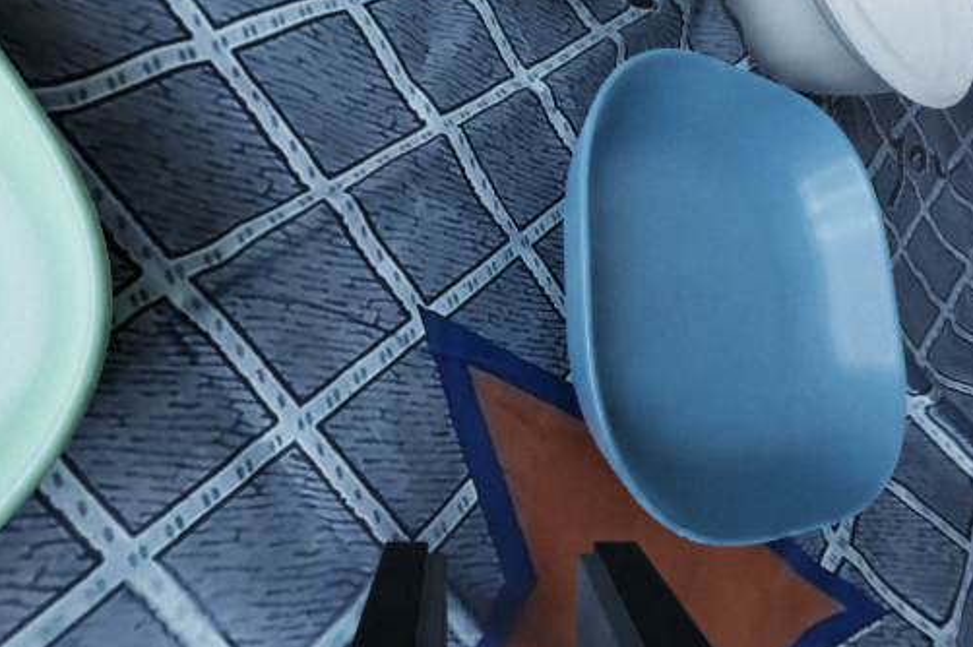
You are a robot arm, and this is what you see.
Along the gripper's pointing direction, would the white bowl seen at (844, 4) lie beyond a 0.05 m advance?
yes

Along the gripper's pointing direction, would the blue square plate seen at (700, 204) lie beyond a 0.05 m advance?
yes

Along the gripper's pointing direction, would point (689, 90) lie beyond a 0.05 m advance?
yes

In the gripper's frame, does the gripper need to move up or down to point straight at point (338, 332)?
up

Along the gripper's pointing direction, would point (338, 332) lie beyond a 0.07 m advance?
no

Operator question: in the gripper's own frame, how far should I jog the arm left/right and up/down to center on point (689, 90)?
right 0.070 m, up 0.119 m

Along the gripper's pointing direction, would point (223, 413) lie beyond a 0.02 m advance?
yes

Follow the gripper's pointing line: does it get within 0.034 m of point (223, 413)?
no

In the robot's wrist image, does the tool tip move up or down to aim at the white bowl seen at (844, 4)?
up

